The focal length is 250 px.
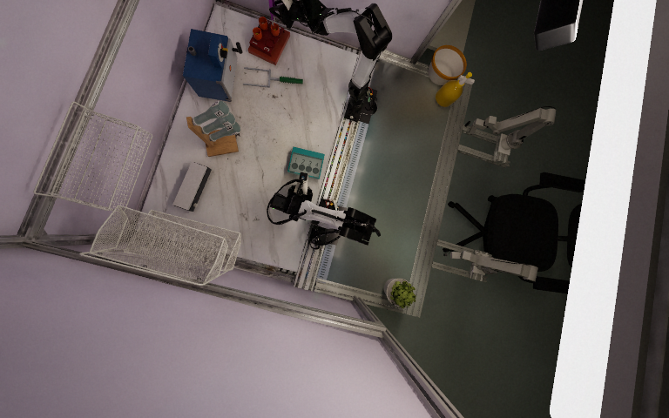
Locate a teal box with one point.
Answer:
(302, 165)

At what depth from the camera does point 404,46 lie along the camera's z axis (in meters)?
1.220

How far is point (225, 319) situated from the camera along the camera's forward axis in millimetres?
562

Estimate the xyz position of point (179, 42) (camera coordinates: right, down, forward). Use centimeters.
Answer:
(-64.6, -69.3, 103.4)

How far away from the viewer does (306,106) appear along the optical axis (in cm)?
117.9

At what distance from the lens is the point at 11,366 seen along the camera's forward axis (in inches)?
11.12

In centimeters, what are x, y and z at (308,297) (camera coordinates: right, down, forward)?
(-10.4, 35.7, 100.3)

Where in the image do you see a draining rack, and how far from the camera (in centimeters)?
[213, 149], 109.3 centimeters

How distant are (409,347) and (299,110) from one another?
185.8cm

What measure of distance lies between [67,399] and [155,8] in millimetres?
1136

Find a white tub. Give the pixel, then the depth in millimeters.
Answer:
(446, 68), 1293 millimeters

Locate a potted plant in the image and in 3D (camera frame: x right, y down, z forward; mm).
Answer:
(404,293), at (283, 342, 1003)

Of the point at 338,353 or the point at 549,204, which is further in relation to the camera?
the point at 549,204

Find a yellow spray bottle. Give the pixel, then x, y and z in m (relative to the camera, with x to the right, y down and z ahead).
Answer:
(452, 91), at (0.554, -0.550, 1.167)

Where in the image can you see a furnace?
[219,50]

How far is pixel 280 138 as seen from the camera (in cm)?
115.0

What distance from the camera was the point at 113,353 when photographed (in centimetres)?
35.1

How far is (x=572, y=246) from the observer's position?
149.9 centimetres

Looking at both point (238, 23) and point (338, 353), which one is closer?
point (338, 353)

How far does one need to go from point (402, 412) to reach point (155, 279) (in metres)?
0.675

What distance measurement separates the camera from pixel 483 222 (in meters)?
2.084

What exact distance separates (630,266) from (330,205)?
0.952m

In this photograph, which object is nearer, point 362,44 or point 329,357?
point 329,357
